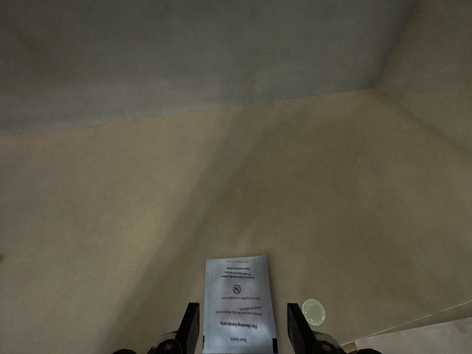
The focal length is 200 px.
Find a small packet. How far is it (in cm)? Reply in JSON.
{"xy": [227, 327], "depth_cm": 17.6}
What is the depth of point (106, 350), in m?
0.17
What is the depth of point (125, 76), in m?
0.34
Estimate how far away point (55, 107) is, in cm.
35.1
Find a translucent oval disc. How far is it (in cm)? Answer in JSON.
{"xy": [310, 309], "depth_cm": 18.1}
